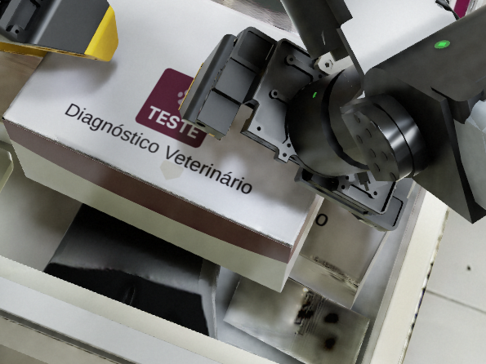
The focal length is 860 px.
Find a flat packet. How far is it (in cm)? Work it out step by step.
Position in the image: (260, 311)
Endpoints: (235, 289), (358, 352)
Apparent span = sqrt((358 - 235)^2 + (352 - 289)^2) = 138 px
Actual span ≈ 11.3 cm
Distance = focal length * actual span / apparent span = 860 * 11.3 / 138 = 70.4 cm
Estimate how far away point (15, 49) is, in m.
0.598
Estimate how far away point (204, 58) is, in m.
0.601
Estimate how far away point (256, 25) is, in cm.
61.7
